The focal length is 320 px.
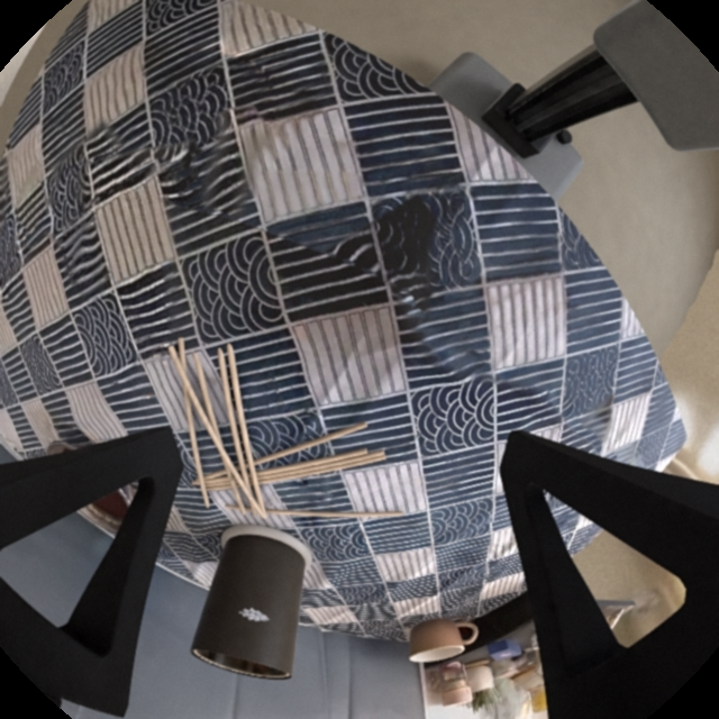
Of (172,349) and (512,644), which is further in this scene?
(512,644)

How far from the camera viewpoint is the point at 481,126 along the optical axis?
601mm

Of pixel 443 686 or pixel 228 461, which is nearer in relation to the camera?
pixel 228 461

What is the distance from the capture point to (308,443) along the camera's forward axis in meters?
0.275

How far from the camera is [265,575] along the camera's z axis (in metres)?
0.272

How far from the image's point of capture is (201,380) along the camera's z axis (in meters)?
0.248

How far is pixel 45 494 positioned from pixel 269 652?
301 mm

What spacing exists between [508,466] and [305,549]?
348 mm

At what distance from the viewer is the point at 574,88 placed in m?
0.302

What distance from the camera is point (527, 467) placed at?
6.3 centimetres

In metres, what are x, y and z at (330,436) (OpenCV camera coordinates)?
(-0.025, 0.067, 0.271)

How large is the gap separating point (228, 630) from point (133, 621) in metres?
0.259

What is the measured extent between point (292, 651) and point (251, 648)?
54 millimetres

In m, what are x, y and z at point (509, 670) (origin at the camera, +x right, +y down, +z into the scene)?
(0.335, 0.693, 0.403)

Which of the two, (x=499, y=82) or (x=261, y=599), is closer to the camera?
(x=261, y=599)

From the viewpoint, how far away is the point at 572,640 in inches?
1.41

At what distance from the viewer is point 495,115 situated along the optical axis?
20.91 inches
